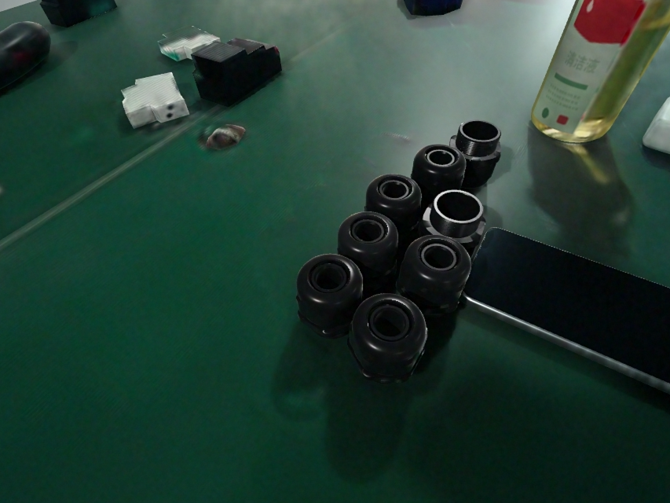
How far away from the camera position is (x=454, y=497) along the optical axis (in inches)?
6.97

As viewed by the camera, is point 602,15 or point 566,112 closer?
point 602,15

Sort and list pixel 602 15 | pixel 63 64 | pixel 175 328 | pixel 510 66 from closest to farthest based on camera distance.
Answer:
pixel 175 328
pixel 602 15
pixel 510 66
pixel 63 64

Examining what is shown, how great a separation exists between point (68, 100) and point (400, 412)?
518mm

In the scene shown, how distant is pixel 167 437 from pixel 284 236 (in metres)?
0.155

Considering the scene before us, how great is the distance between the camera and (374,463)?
187mm

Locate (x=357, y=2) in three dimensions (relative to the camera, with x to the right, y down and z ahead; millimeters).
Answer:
(40, -430, 624)

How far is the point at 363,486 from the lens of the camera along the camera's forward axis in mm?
181

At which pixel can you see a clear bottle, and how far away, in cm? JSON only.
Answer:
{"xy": [591, 100], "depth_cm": 31.4}

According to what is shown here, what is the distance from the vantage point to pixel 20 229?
0.305 meters

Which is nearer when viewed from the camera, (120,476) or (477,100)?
(120,476)

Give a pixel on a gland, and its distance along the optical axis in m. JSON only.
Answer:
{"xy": [448, 207], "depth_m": 0.255}

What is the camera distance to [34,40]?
0.488 meters

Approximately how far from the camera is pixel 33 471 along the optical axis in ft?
0.623

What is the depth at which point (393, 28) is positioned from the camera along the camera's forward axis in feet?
1.793

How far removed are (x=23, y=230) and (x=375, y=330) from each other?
31.4cm

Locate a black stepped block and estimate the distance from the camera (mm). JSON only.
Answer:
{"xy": [223, 69], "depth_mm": 390}

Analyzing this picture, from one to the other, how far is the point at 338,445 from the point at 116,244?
231mm

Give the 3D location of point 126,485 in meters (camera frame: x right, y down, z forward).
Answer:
(-0.107, 0.120, 0.185)

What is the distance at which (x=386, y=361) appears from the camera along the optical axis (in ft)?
0.586
